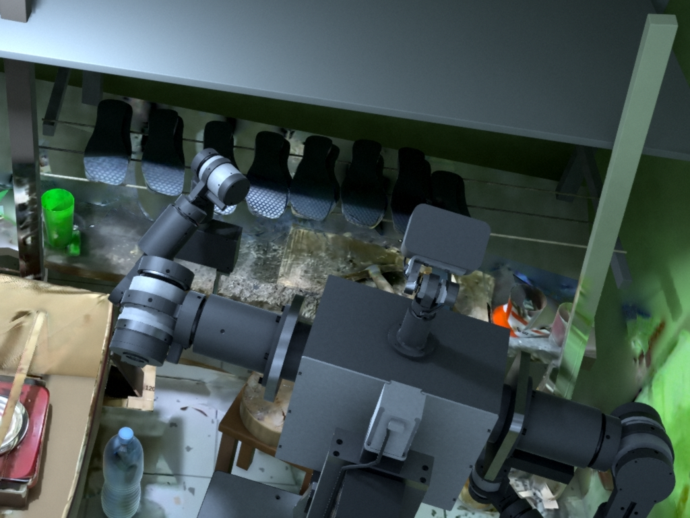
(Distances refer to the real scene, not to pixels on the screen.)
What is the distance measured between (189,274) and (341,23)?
0.67 m

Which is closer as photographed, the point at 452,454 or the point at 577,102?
the point at 452,454

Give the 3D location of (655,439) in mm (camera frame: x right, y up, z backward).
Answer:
(456, -265, -1532)

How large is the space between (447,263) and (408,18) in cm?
81.1

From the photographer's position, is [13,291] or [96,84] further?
[96,84]

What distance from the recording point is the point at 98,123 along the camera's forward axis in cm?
218.9

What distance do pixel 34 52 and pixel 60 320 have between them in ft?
2.42

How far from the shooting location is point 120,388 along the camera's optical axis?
233.5 centimetres

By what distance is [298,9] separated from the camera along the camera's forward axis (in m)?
2.00

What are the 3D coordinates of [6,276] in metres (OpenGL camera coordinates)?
(-0.718, -0.036, -2.212)

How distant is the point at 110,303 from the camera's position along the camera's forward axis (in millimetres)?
2233

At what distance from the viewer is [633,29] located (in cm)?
221.6

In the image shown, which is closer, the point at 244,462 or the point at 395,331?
the point at 395,331

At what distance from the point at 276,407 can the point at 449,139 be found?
109.8 cm

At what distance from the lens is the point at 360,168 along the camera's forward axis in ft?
7.32

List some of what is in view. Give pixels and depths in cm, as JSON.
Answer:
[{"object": "sole", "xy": [158, 144], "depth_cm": 216.9}, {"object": "clear water bottle", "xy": [122, 479], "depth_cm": 226.7}, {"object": "wooden stool", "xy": [228, 444], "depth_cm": 226.5}]

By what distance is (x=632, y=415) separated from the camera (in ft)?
5.21

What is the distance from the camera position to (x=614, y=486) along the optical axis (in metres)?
1.54
